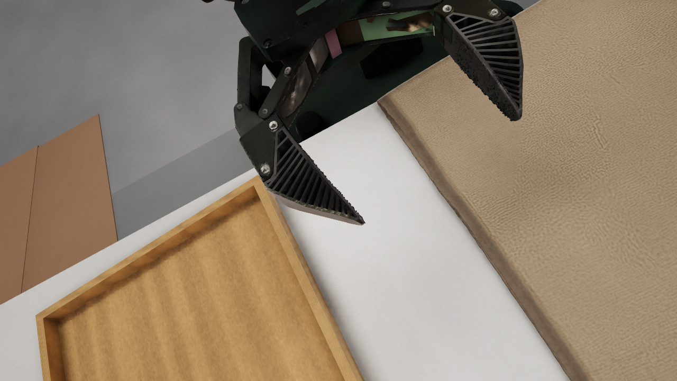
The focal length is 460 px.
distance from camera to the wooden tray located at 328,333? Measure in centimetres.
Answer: 35.3 cm
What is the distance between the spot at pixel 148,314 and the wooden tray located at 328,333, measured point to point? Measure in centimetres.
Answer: 18.7 cm
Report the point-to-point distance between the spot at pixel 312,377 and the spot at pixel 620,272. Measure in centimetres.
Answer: 24.2 cm
